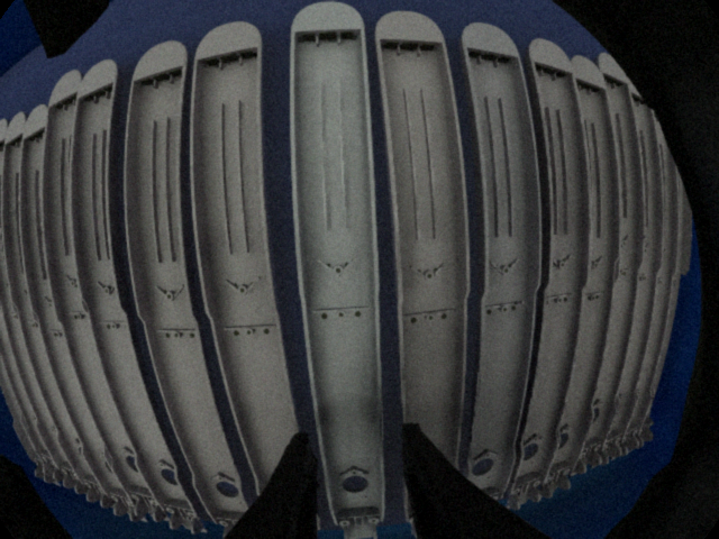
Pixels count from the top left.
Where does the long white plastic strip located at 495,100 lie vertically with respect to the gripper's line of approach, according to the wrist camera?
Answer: According to the wrist camera, the long white plastic strip located at 495,100 sits relative to the claw's center line at 11.4 cm up.
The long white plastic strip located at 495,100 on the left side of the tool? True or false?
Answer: False.
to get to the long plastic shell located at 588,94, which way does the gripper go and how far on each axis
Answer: Relative to the gripper's fingertips, the long plastic shell located at 588,94 is positioned 12.6 cm to the right, 13.2 cm up and 5.9 cm forward.
